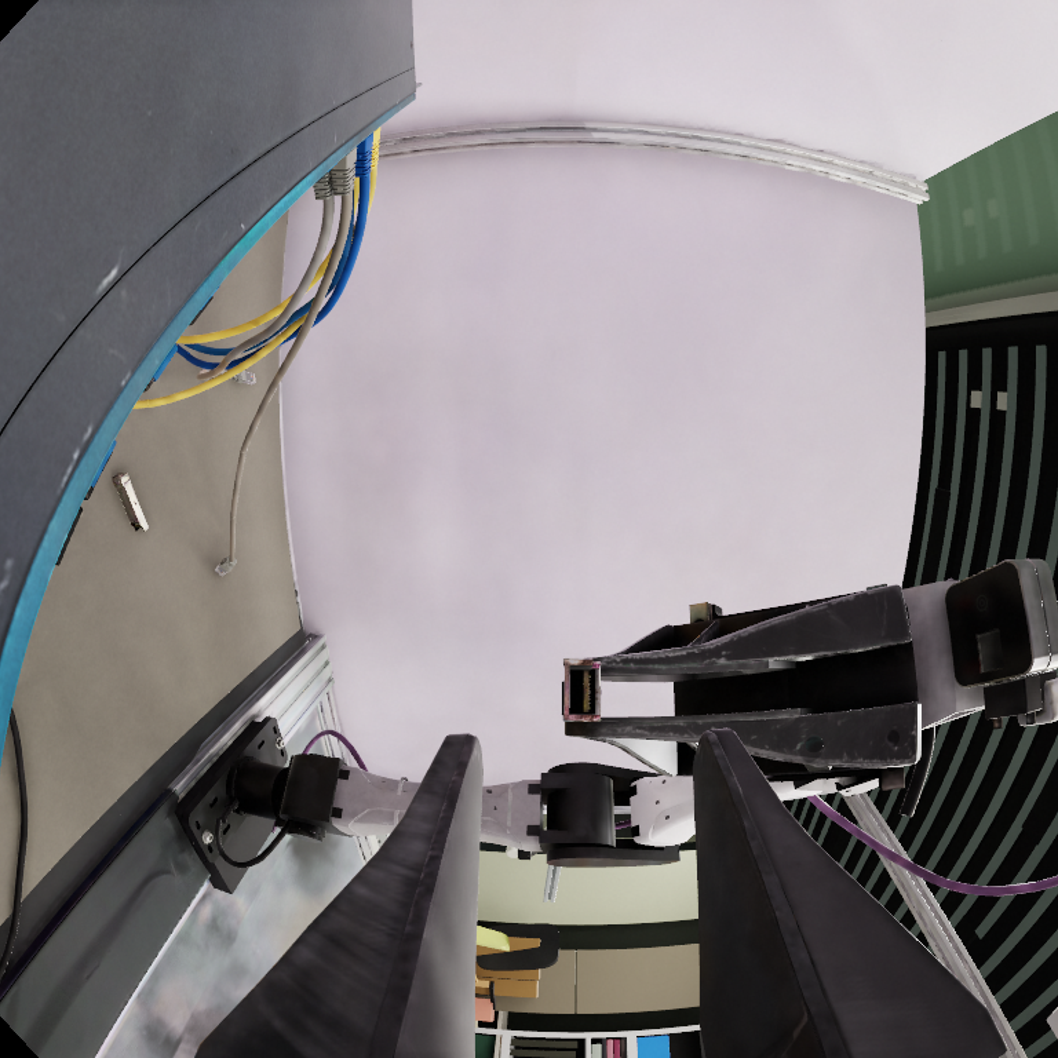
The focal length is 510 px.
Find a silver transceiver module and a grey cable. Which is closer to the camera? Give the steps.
Silver transceiver module: pixel (576, 695), depth ~ 11.3 cm
Grey cable: pixel (208, 374), depth ~ 31.1 cm
Compare the depths: 11.3 < 31.1
Closer: silver transceiver module
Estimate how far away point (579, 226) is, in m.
0.60
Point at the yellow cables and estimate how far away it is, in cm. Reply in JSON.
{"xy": [258, 356], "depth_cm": 28.8}
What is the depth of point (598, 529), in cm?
70.3
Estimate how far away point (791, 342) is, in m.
0.64
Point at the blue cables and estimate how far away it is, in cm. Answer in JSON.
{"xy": [334, 296], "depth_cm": 26.5}
